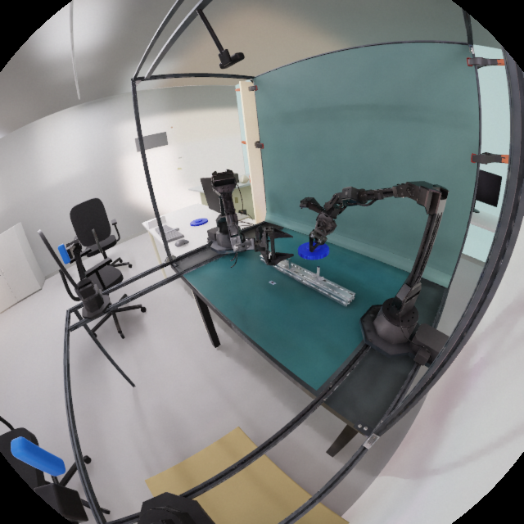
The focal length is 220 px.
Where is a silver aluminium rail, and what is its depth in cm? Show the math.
Location: (322, 286)
Edge pixels: (309, 287), (320, 267)
Span in the image = sqrt((320 - 309)**2 + (287 - 267)**2) = 23 px
Actual span ~ 9.1 cm
Depth = focal length * actual span / span in the image = 220 * 9.1 / 23 = 87.0 cm
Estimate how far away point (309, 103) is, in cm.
89.9
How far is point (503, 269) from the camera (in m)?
0.111
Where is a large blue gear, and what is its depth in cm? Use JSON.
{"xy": [304, 253], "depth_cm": 81.8}
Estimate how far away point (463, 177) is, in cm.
53.5
